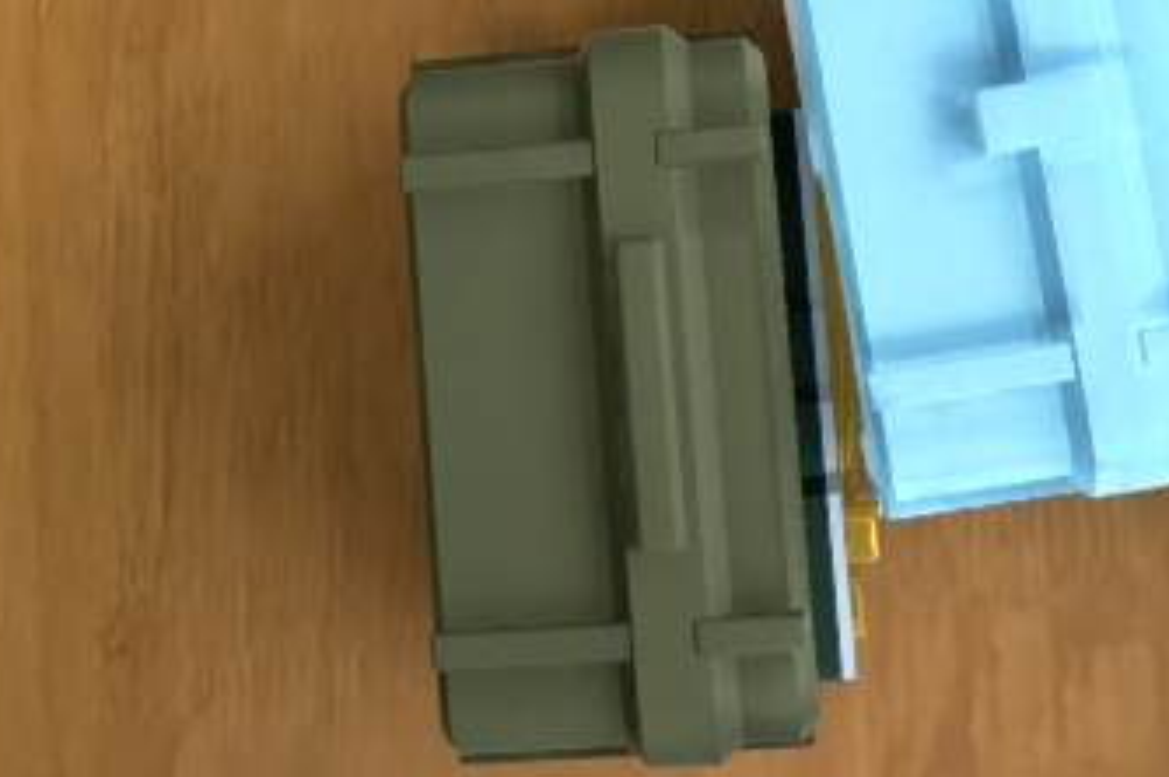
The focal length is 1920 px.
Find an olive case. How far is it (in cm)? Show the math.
Pixel: (589, 232)
Opposite edges: (619, 28), (668, 769)
Apparent size = sqrt((668 - 619)^2 + (769 - 28)^2) = 743 px
Real size: about 9.4 cm
Distance from the camera = focal length * real size / apparent size = 1920 * 9.4 / 743 = 24.3 cm
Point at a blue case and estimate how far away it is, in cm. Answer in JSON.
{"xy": [1051, 351], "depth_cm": 23.8}
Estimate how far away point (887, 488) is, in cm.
24.5
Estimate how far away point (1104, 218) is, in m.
0.238
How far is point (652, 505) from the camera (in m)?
0.240
